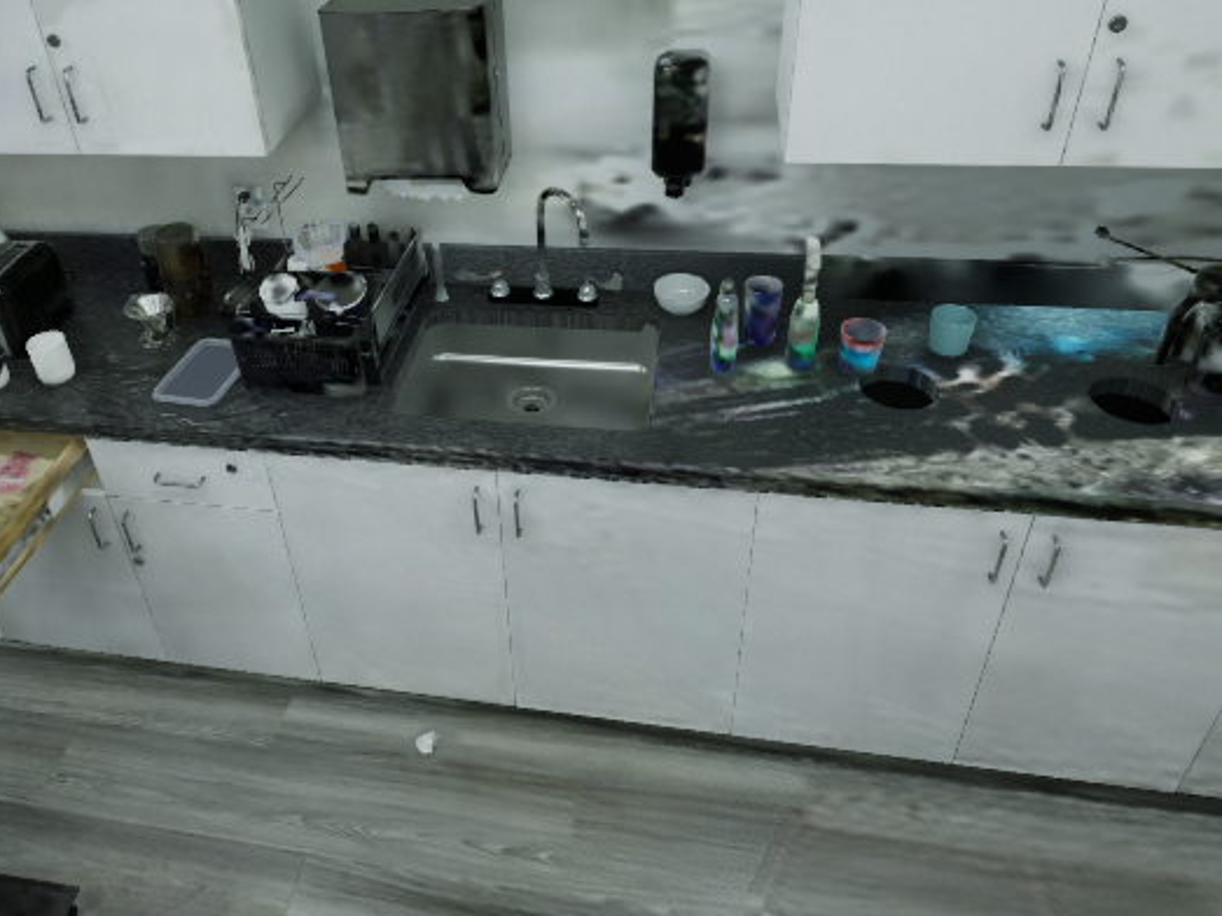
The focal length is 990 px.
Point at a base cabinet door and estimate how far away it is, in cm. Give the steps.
Pixel: (900, 674)
Edge pixels: (745, 610), (992, 638)
Size in pixels = √((992 - 745)² + (638 - 610)²) = 249 px
Real size ≈ 44.6 cm
Distance = focal length × real size / size in pixels = 990 × 44.6 / 249 = 177.3 cm
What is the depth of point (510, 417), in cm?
214.9
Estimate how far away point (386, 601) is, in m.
2.144
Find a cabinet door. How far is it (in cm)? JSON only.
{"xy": [157, 15], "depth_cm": 178.1}
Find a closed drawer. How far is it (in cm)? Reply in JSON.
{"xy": [183, 466], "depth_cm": 203.3}
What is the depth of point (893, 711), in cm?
201.2
